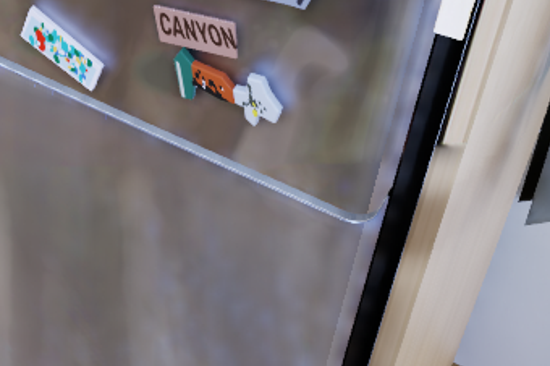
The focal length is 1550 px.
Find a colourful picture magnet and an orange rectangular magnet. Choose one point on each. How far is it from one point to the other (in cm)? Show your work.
Colourful picture magnet: at (44, 28), depth ~ 154.6 cm
Orange rectangular magnet: at (209, 39), depth ~ 145.4 cm
Gap across the image ~ 16.7 cm
Depth gap = 154.6 - 145.4 = 9.2 cm
Straight-line distance = sqrt(gap across the image**2 + depth gap**2) = sqrt(16.7**2 + 9.2**2) = 19.1 cm
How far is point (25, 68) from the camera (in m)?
1.628
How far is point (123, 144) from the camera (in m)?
1.616
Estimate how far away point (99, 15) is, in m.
1.508
